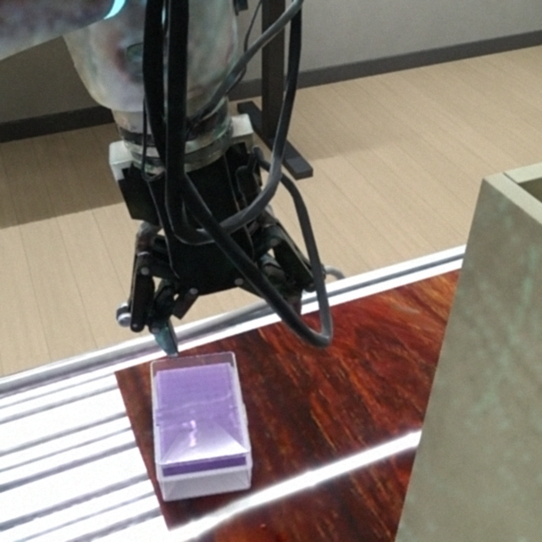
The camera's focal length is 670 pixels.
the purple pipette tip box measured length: 13 centimetres.
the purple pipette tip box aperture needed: 8 centimetres.
